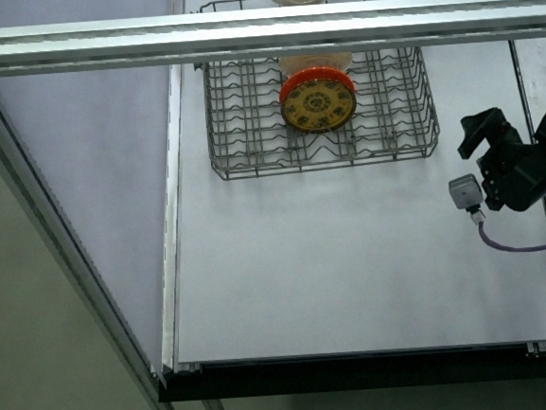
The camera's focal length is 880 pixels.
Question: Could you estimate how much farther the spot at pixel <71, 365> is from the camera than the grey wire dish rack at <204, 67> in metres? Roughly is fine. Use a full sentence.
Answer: Subtracting the depth of the grey wire dish rack at <204, 67> from that of the spot at pixel <71, 365> gives 0.6 metres.

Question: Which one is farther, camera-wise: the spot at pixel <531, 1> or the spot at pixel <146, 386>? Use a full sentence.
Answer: Between the spot at pixel <531, 1> and the spot at pixel <146, 386>, the object deeper in the scene is the spot at pixel <146, 386>.

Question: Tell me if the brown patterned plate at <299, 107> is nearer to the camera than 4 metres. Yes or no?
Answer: yes

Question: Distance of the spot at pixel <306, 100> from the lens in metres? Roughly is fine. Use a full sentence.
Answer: The estimated depth of the spot at pixel <306, 100> from the camera is 1.7 metres.

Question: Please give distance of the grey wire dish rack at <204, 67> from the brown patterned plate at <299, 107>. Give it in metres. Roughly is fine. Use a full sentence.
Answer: Taking depth into account, the grey wire dish rack at <204, 67> and the brown patterned plate at <299, 107> are 0.2 metres apart.

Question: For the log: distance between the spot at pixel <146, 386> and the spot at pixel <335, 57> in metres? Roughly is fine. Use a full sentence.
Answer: The spot at pixel <335, 57> lies at a distance from the spot at pixel <146, 386> of about 0.7 metres.

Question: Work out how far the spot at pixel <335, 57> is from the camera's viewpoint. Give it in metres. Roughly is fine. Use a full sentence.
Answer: The distance from the camera to the spot at pixel <335, 57> is 1.8 metres.

